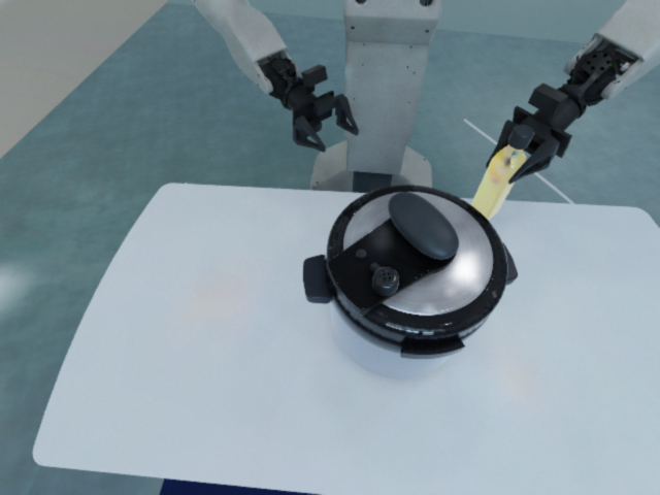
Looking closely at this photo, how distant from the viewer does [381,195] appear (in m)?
0.556

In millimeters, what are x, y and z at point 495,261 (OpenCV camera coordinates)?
(221, 19, 487)

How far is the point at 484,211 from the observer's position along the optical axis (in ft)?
2.311

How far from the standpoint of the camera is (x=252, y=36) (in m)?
0.779

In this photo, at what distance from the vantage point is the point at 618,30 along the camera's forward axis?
577 millimetres

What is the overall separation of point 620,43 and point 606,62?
32mm

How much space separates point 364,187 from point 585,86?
681 millimetres

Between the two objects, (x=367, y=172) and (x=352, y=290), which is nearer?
(x=352, y=290)

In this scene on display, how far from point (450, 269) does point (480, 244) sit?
0.211ft

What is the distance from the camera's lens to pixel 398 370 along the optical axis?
0.584m

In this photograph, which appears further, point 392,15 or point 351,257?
point 392,15

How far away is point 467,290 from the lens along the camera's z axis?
1.506 feet

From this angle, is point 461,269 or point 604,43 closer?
point 461,269

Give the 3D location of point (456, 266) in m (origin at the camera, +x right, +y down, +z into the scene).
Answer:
(0.164, 0.025, 0.473)

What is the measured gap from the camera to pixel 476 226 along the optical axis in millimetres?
516

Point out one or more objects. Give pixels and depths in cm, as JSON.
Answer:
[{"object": "yellow bottle", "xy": [509, 158], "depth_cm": 59.7}]

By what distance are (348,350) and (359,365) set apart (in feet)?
0.127

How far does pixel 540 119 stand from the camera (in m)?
0.597
